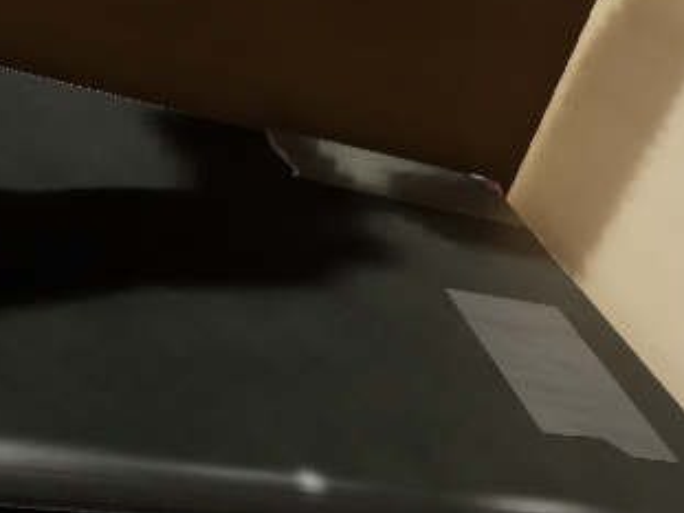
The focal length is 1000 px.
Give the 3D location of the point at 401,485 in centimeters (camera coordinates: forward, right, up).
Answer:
(26.5, 1.6, -5.8)

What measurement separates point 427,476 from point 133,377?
8.1 cm

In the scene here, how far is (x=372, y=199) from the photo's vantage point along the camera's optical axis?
17.00 inches

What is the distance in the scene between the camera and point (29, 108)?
0.386 metres

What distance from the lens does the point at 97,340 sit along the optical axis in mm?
273

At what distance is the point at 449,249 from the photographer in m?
0.413

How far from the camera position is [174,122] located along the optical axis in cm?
42.8

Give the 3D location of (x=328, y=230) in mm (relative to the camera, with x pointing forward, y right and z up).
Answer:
(387, -5, 11)

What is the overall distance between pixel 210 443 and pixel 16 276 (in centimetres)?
7.8

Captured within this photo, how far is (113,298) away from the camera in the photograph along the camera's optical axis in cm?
29.3

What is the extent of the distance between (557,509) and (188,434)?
10.4cm

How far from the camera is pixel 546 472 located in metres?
0.294

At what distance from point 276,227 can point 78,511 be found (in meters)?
0.156

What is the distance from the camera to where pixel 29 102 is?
392 mm

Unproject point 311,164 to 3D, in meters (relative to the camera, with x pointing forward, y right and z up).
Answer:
(0.441, -0.013, 0.041)

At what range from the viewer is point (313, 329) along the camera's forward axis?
0.318 m
